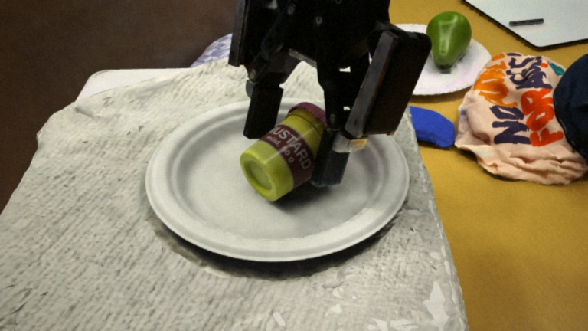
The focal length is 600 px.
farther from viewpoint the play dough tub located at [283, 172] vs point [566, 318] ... point [566, 318]
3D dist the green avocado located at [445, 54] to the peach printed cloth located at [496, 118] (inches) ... 7.3
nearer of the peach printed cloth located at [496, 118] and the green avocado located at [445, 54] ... peach printed cloth
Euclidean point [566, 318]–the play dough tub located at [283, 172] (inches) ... 11.8
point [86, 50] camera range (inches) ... 23.7
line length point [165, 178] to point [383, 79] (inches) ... 6.2
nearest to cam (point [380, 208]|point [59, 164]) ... point [380, 208]
